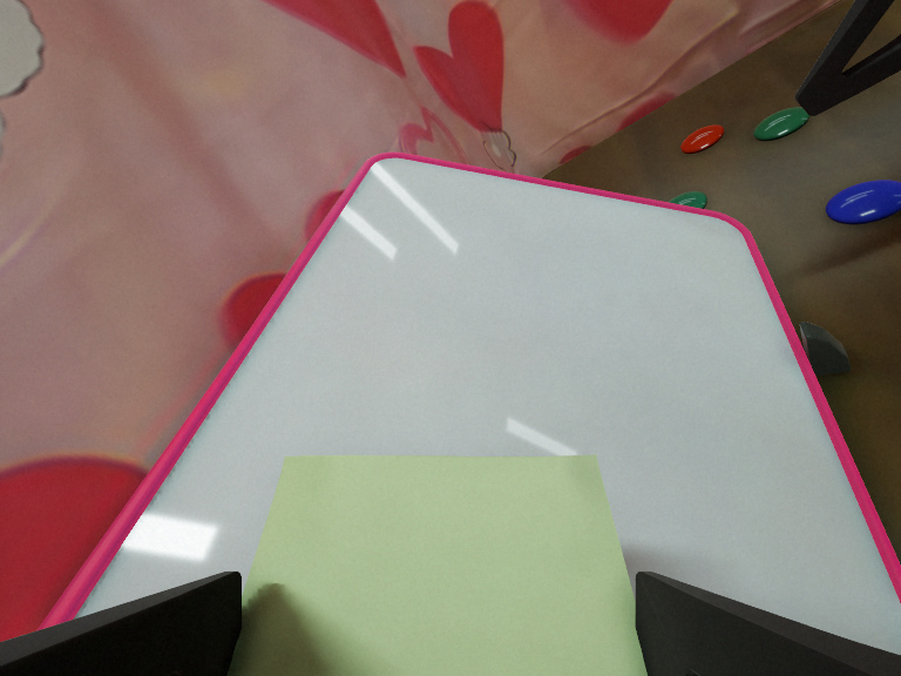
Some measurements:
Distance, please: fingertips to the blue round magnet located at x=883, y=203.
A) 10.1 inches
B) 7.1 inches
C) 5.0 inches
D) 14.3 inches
D
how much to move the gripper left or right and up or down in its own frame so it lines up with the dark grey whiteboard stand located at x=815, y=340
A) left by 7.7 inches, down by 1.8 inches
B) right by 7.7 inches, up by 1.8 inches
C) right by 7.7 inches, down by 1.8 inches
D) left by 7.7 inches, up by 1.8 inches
B
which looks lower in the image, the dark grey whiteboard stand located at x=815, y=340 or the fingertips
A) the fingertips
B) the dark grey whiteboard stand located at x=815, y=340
A
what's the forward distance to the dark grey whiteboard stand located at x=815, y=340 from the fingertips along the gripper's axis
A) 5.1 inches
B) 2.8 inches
A
